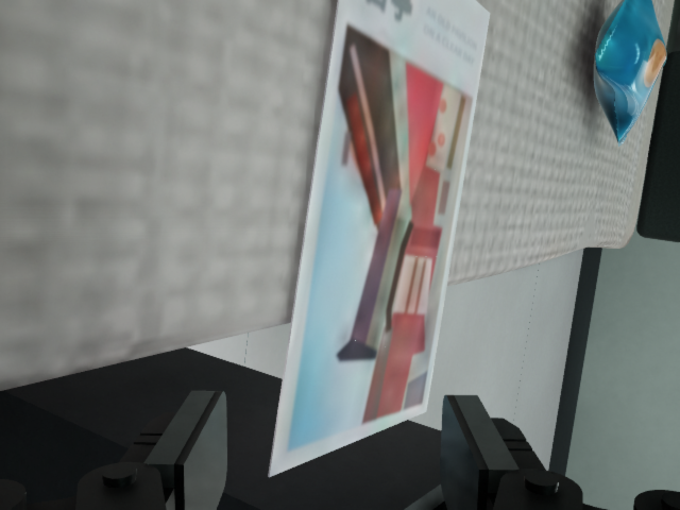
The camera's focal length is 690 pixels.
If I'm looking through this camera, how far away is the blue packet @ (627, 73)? 33.4 centimetres.
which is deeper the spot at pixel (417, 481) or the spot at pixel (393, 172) The more distant is the spot at pixel (417, 481).
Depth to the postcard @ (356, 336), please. That's 19.8 centimetres.
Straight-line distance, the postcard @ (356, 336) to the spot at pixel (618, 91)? Approximately 22.8 centimetres.
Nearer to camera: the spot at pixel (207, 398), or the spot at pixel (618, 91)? Pretty sure it's the spot at pixel (207, 398).
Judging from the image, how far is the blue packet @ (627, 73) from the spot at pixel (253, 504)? 26.0 centimetres
